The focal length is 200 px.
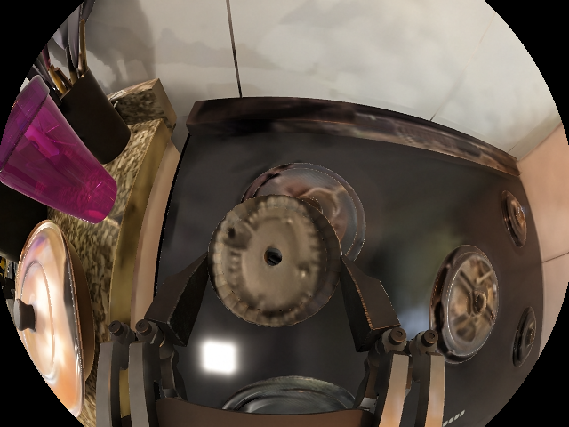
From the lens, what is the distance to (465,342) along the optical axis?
148mm

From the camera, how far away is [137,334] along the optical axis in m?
0.05

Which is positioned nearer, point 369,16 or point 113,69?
point 369,16

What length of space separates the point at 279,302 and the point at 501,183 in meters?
0.52

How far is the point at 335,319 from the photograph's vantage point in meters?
0.18

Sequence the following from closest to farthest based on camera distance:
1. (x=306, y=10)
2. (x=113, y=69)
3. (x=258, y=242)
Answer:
(x=258, y=242) < (x=306, y=10) < (x=113, y=69)

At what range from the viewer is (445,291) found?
172 mm

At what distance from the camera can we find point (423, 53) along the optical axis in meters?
0.16

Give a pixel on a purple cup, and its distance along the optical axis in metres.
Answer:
[66,184], 0.111 metres

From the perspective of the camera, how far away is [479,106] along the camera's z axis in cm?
19.5

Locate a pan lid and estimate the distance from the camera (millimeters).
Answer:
(60, 247), 120 millimeters

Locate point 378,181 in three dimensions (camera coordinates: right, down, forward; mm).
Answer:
(119, -40, 235)

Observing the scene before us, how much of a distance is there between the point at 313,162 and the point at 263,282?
17.7cm

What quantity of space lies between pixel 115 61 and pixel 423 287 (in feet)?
1.66

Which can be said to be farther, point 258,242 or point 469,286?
point 469,286

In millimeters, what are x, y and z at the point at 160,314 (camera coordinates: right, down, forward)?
(-49, 40, 63)

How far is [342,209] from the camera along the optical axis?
0.21 metres

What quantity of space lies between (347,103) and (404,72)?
100mm

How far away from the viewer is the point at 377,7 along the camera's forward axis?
0.12 m
